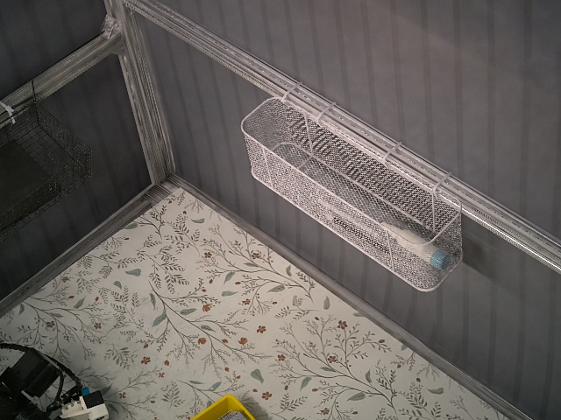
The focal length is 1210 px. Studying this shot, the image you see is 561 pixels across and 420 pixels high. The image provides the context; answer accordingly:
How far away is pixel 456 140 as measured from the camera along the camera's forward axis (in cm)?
169.8

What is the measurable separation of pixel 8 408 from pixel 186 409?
1.006 ft

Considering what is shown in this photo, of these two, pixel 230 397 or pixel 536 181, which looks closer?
pixel 536 181

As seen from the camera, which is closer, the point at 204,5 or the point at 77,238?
the point at 204,5

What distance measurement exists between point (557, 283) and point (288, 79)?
53.7 cm

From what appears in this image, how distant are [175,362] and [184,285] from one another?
0.17 meters

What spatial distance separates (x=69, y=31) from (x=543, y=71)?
99.5cm

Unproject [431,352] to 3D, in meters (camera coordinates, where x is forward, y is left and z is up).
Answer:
(2.128, -0.266, -0.250)

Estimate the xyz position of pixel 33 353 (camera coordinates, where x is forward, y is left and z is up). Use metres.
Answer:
(2.016, 0.409, -0.237)

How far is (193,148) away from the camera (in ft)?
7.82

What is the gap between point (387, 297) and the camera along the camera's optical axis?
2.16 m

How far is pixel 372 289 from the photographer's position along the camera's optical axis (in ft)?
7.16

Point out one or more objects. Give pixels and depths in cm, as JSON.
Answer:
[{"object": "white mesh basket", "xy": [406, 278], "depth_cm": 178.3}, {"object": "black wire basket", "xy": [9, 108], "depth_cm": 209.6}]

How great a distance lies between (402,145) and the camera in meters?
1.81

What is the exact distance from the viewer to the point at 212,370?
7.045ft

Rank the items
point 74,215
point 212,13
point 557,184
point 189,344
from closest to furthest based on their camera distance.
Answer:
point 557,184
point 212,13
point 189,344
point 74,215

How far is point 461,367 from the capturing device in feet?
6.87

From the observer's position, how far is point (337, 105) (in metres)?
1.89
